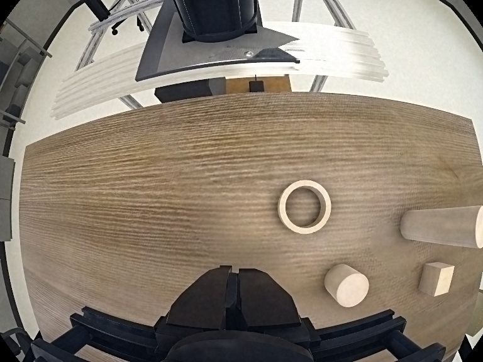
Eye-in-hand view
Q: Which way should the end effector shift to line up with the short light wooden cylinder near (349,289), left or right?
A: right
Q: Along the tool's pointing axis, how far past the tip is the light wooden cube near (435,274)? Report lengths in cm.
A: about 3.8 cm
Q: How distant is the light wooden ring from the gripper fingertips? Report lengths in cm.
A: about 10.2 cm
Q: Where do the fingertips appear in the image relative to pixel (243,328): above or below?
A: above
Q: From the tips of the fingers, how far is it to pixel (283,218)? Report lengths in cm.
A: about 7.6 cm
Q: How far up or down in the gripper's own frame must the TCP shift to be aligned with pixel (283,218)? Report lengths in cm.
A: 2.8 cm up
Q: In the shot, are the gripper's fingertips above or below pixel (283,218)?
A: below
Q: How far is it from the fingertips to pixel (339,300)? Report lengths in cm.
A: about 9.3 cm
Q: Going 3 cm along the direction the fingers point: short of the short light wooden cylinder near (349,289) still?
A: yes
